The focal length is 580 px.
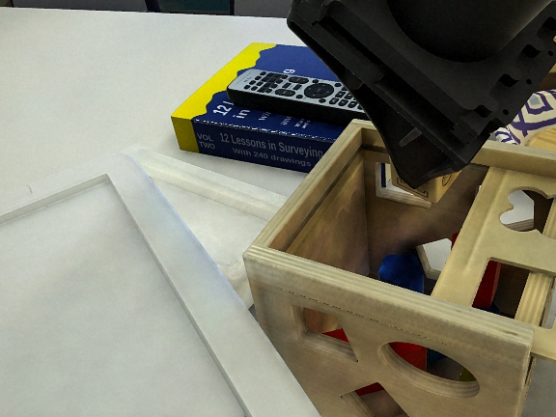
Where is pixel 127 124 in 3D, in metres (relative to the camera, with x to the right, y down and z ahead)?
(-0.183, -0.103, 0.708)

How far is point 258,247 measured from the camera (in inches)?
11.69

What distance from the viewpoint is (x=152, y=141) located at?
668 mm

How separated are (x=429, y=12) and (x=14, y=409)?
9.77 inches

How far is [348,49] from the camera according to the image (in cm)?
23.7

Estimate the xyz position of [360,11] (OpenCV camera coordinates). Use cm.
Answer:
(3.2, -7.6, 22.3)

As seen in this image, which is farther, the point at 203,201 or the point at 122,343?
the point at 203,201

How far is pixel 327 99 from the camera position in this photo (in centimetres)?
55.0

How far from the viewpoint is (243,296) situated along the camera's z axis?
44.2 cm

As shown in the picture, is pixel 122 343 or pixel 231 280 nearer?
pixel 122 343

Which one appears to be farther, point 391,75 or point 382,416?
point 382,416

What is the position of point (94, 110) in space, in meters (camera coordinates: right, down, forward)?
(-0.237, -0.126, 0.747)

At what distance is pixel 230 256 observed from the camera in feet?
1.59

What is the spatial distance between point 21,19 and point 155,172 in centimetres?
67.2

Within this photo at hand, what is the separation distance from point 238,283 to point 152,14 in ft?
2.30

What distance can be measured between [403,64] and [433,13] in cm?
2.2

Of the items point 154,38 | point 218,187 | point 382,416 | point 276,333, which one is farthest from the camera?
point 154,38

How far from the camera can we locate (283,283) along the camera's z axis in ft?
0.95

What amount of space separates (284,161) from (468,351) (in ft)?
1.18

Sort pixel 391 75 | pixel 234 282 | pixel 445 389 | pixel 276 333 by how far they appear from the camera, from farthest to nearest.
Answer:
pixel 234 282 > pixel 276 333 > pixel 445 389 > pixel 391 75

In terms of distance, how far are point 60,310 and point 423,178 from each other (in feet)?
0.68

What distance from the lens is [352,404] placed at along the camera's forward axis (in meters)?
0.34

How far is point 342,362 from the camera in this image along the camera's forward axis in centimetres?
30.8
